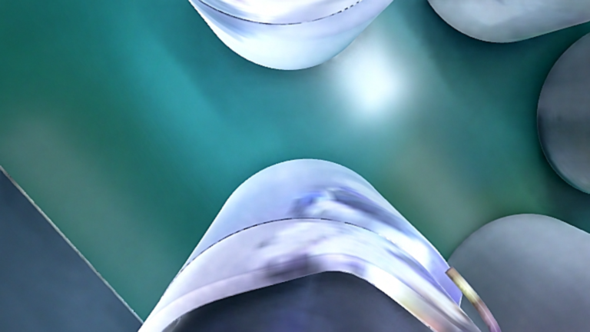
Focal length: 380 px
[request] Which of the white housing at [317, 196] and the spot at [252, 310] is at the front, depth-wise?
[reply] I'd say the spot at [252, 310].
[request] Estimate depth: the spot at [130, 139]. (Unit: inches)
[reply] Close to 8.0 inches.
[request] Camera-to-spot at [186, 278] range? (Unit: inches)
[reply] Around 3.2 inches.
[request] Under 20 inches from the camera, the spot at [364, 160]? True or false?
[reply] True.
